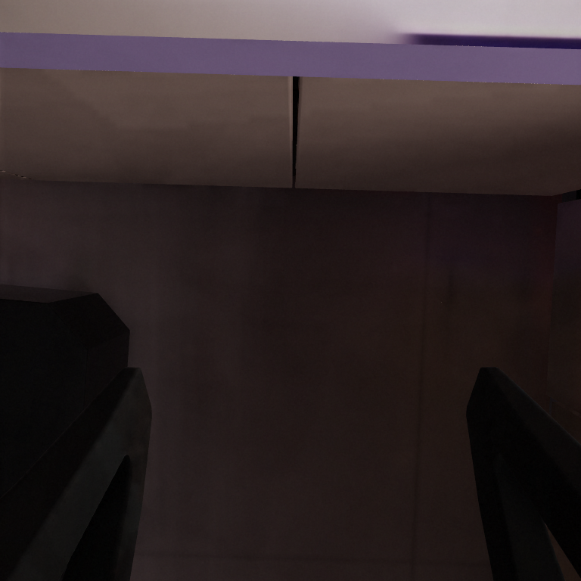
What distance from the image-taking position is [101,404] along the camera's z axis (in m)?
0.088

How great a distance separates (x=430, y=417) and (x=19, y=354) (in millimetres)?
717

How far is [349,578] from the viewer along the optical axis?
1.078 meters

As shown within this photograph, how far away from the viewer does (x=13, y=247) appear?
3.410 feet

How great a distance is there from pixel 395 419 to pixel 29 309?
26.14 inches

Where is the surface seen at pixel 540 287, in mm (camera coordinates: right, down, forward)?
(465, -6, 1041)

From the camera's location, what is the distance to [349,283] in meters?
1.041

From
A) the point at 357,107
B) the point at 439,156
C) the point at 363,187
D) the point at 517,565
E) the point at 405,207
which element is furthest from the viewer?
the point at 405,207

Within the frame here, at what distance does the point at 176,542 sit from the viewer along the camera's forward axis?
1.075m

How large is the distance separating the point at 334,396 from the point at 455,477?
27.9 cm

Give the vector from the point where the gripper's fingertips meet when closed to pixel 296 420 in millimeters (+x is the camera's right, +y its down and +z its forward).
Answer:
(9, 227, 954)

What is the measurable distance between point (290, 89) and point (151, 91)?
0.312 feet

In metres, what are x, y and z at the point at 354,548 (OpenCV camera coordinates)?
(0.123, 0.496, 1.074)

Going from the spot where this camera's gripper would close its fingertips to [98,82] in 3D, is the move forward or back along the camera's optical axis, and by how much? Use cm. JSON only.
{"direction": "forward", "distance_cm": 26.0}

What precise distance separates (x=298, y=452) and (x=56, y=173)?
64.6cm

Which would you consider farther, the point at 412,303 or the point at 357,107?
the point at 412,303

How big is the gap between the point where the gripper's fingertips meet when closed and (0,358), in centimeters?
80.9

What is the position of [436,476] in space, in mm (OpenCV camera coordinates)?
(279, 355, 1065)

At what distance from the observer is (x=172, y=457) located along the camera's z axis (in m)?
1.064

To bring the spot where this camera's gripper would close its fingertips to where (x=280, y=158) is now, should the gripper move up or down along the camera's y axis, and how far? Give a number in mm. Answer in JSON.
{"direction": "up", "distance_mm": 168}

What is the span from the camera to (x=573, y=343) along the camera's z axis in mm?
876

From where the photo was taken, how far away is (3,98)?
41.2 cm

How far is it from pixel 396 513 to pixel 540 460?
1.084m

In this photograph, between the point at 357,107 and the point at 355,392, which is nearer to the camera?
the point at 357,107

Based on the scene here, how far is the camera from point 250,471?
106.5 cm

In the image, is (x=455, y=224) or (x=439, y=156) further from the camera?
(x=455, y=224)

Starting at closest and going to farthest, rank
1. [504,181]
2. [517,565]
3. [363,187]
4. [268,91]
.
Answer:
[517,565], [268,91], [504,181], [363,187]
